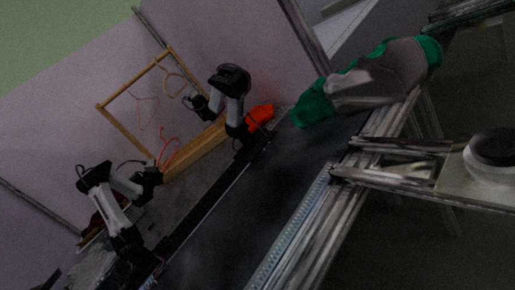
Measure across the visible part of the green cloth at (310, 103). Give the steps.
True span: about 13.9 cm
Edge pixels: (289, 113), (326, 97)
Span in pixels = sqrt((326 - 289)^2 + (113 - 97)^2) = 40 px
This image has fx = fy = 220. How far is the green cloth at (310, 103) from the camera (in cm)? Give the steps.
Depth = focal length * true span / span in pixels = 220 * 13.9 / 40 = 76.5 cm
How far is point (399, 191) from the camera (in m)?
0.467
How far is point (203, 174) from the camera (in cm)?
113.3
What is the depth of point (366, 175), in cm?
53.1
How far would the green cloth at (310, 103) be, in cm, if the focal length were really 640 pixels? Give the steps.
Depth = focal length * true span / span in pixels = 640 * 13.9 / 40 = 222.4 cm
